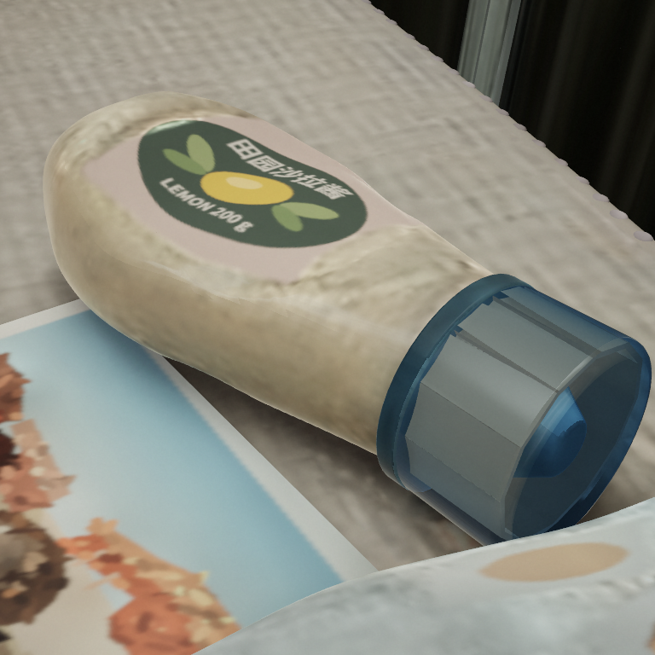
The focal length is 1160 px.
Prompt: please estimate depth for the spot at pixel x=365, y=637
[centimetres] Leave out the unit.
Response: 18.1

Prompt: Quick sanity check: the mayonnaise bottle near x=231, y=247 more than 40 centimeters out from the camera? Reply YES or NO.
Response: NO

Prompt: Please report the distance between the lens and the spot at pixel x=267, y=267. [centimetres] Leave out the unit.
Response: 25.3

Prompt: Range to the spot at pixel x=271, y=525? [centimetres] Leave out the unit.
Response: 24.4

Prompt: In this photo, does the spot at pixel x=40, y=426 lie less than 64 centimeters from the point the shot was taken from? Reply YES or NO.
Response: YES

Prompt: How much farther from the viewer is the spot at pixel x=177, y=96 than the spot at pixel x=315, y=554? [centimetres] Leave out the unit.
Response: 6.8

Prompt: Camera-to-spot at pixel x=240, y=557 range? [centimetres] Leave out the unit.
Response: 23.6

